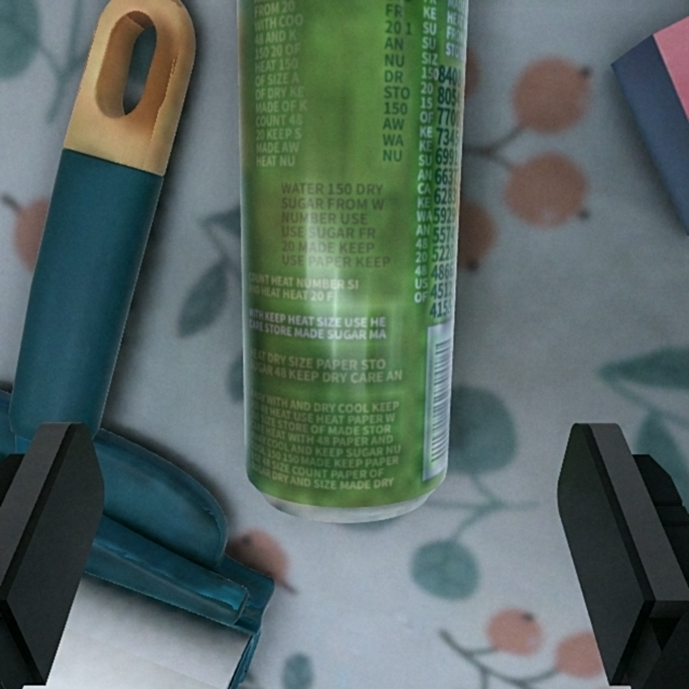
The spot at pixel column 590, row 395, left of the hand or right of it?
right
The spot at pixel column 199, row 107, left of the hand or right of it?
left
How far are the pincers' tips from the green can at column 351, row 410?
3.9cm
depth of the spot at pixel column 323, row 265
17.3cm
